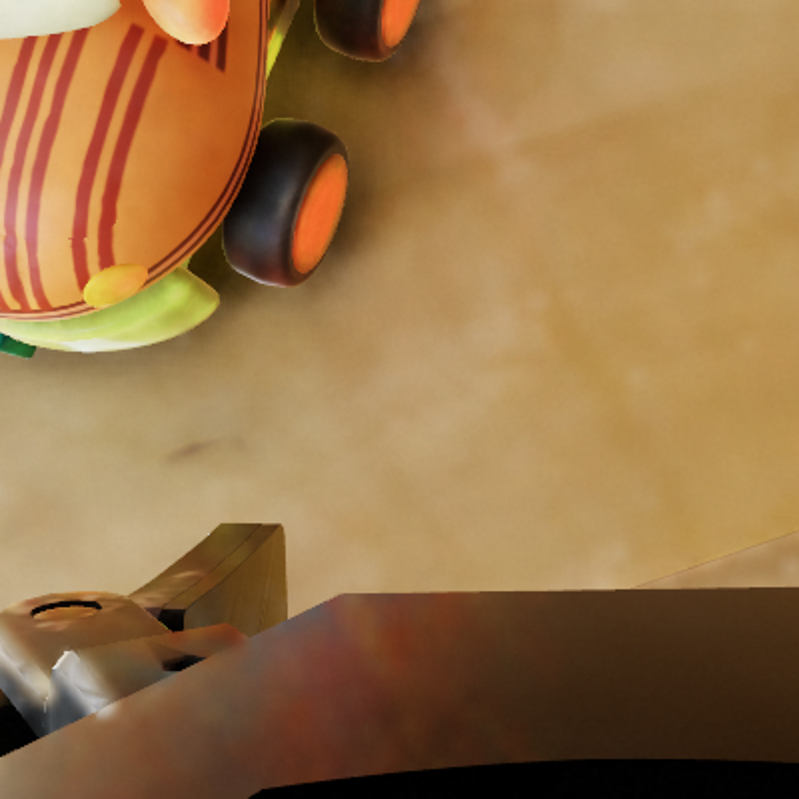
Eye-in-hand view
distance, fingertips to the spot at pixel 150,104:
96 millimeters
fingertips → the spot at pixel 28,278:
101 millimeters
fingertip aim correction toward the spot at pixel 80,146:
Left: 74 millimeters, up: 55 millimeters
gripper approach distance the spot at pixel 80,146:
32 millimeters
